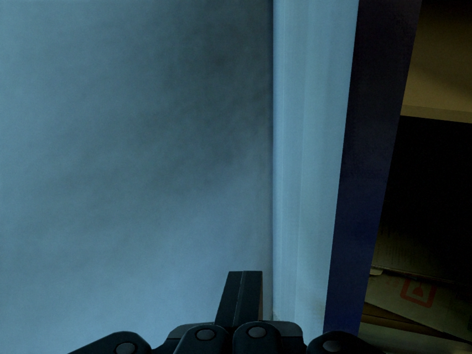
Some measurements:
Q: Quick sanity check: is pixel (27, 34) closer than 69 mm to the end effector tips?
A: Nope.
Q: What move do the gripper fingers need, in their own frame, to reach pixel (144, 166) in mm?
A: Left by 84 mm / up by 13 mm / forward by 161 mm.
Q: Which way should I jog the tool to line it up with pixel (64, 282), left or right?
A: Left.
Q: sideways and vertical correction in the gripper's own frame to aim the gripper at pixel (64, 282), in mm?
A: Left by 109 mm / down by 37 mm.
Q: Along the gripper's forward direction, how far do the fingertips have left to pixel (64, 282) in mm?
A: Around 86 mm.
